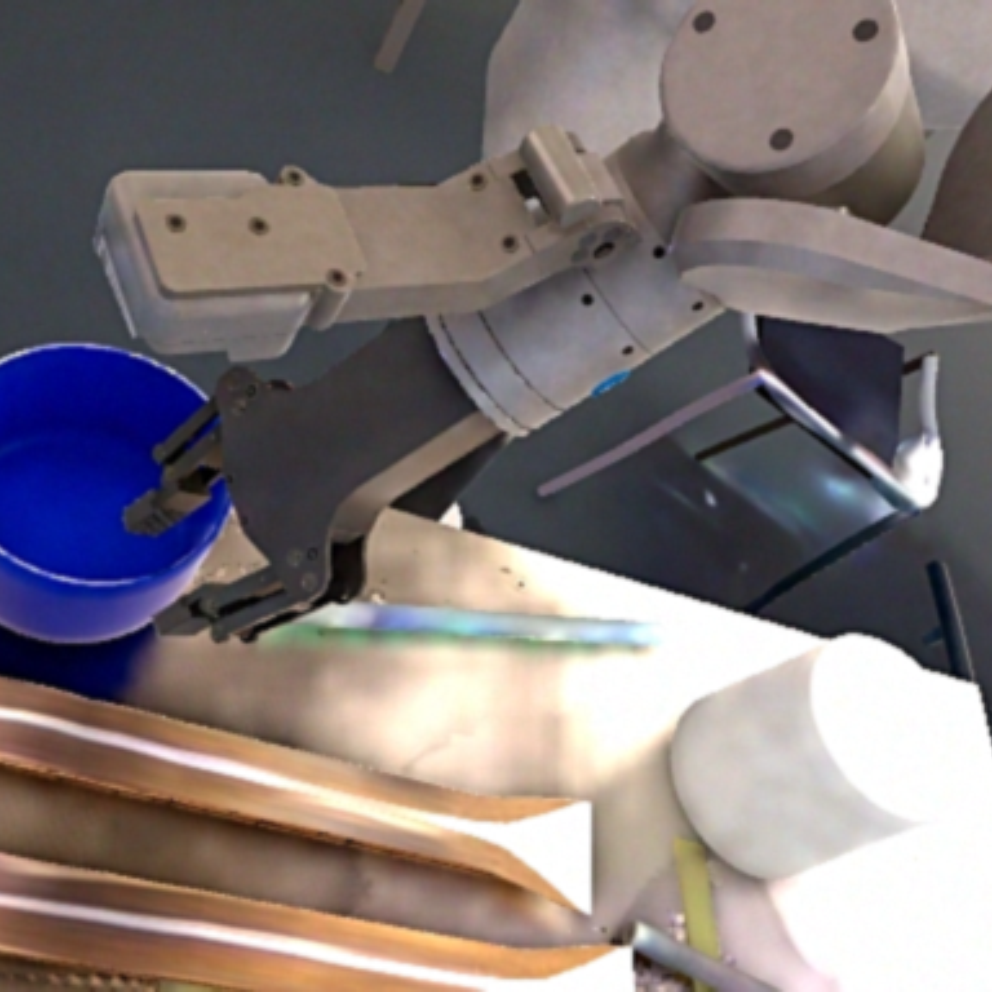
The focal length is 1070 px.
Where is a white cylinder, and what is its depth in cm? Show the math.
Pixel: (882, 760)
Edges: (682, 807), (950, 705)
Size in the image = sqrt((950 - 682)**2 + (807 - 705)**2) = 287 px
Real size ~ 13.7 cm
Depth = focal length * real size / size in the image = 1070 * 13.7 / 287 = 51.1 cm
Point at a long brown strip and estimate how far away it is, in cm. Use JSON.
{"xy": [202, 784], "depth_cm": 43.8}
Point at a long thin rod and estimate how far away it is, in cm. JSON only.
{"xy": [644, 631], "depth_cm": 58.0}
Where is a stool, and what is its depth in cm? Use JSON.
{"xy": [807, 370], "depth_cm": 140.1}
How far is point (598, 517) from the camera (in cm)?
184.7
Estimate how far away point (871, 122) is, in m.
0.254
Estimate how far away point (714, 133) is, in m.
0.267
